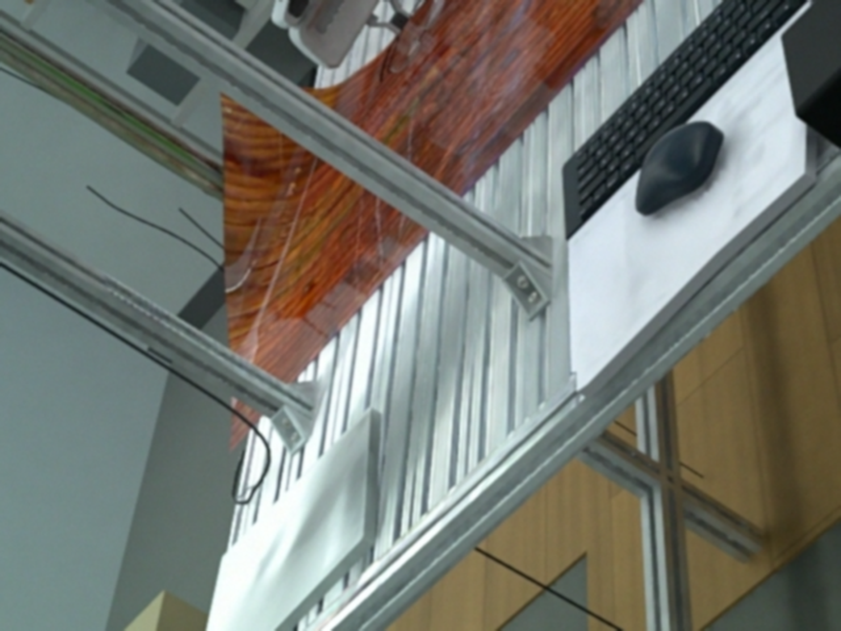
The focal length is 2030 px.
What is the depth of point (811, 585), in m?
2.580
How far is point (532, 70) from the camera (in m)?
2.139
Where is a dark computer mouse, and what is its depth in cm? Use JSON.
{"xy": [689, 153], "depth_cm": 158.8}
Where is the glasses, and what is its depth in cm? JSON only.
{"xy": [414, 46], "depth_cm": 255.7}
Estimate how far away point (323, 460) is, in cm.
199.7
